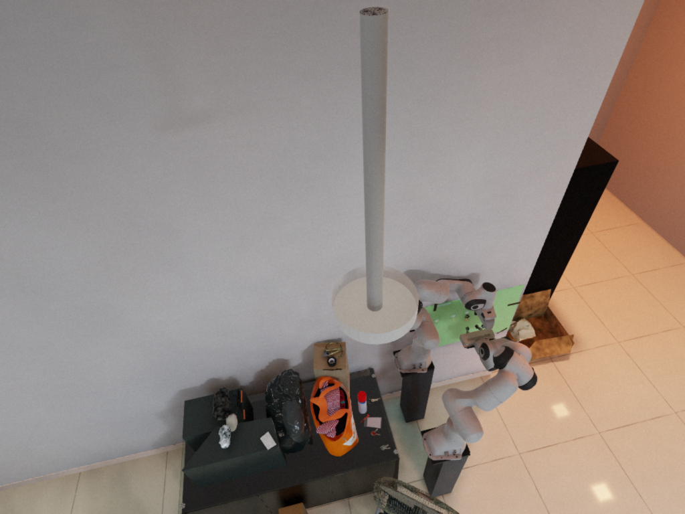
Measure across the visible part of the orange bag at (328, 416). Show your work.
Physical size ≈ 23.7 cm
Edges: (313, 419), (352, 412)
Apparent size = √((352 - 313)² + (419 - 412)²) = 40 px
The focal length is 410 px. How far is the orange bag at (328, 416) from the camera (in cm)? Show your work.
Depth = focal length × physical size / apparent size = 410 × 23.7 / 40 = 242.9 cm
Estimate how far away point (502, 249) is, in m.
2.133
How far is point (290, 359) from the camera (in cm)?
243.5
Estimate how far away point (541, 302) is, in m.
3.422
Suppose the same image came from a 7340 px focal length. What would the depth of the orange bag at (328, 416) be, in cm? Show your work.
Depth = focal length × physical size / apparent size = 7340 × 23.7 / 40 = 4348.9 cm
